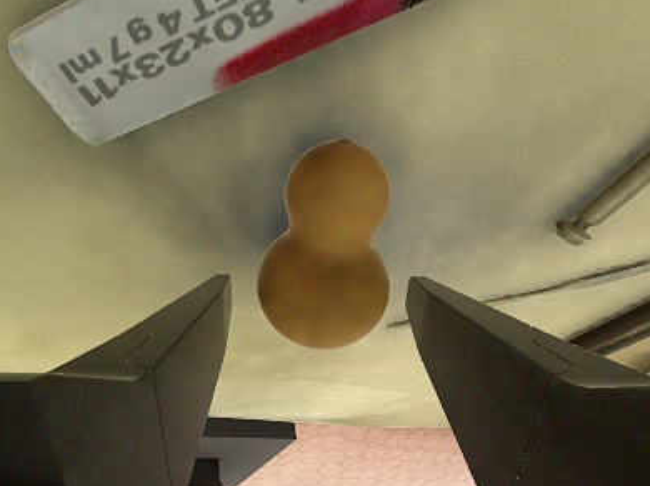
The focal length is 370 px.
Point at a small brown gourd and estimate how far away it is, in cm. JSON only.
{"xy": [329, 225], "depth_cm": 7.8}
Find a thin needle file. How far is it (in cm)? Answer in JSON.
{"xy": [607, 277], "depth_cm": 14.4}
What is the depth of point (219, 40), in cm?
6.3
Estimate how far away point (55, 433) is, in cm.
3.7
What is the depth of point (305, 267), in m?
0.085
